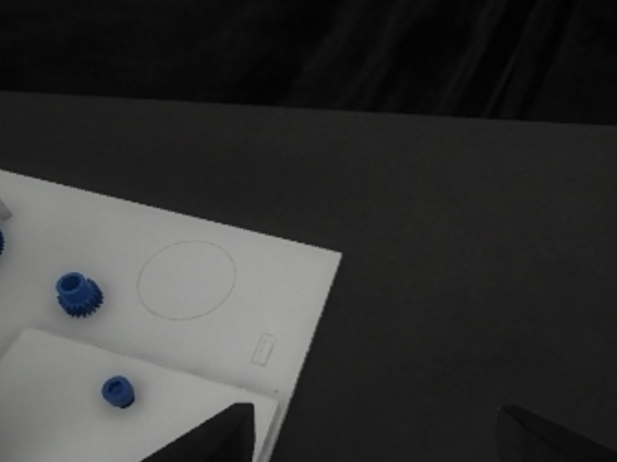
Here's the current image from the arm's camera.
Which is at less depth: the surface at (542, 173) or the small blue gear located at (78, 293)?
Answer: small blue gear located at (78, 293)
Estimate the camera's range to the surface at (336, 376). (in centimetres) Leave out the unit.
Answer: 27.2
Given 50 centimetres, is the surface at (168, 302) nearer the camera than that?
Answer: Yes.
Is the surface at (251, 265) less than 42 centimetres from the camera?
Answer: Yes.
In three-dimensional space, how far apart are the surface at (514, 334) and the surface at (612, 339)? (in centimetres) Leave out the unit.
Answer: 6.0
